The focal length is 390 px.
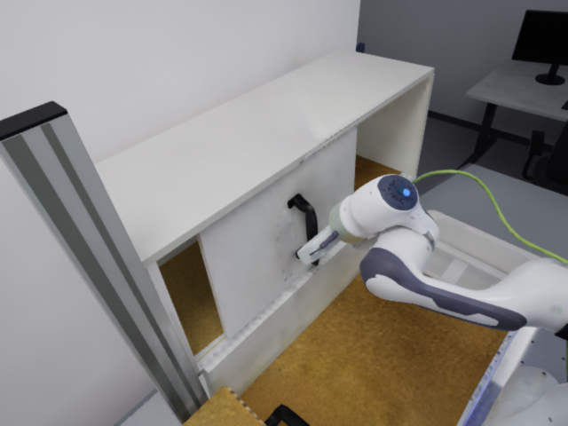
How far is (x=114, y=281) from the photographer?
57.3 cm

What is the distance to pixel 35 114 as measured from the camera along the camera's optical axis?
1.396 feet

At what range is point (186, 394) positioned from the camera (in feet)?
2.764

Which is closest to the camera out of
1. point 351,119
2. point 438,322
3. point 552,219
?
point 351,119

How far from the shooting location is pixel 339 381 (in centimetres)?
108.9

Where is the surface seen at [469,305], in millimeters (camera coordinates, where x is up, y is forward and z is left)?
(-142, 593, -284)

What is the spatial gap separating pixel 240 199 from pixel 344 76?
61.3 centimetres

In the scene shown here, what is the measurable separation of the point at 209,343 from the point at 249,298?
0.483 feet

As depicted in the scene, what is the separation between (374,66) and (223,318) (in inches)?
34.15

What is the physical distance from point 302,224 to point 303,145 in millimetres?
204

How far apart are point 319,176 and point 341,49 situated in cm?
63.2

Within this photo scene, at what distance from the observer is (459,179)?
2.045 meters

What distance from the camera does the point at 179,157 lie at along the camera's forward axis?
2.836 feet

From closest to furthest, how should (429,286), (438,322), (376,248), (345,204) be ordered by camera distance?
(429,286) → (376,248) → (345,204) → (438,322)

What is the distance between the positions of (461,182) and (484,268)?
31.78 inches

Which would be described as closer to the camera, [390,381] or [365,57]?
[390,381]

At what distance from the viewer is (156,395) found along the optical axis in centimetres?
130.5

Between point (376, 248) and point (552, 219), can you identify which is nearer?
point (376, 248)

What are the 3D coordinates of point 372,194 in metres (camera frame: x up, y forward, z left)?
(0.031, 0.651, -0.148)

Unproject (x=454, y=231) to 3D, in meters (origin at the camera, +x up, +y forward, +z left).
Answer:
(-0.065, 1.395, -0.614)

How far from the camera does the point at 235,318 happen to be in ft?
3.011

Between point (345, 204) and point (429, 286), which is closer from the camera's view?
point (429, 286)

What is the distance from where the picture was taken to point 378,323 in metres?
1.216
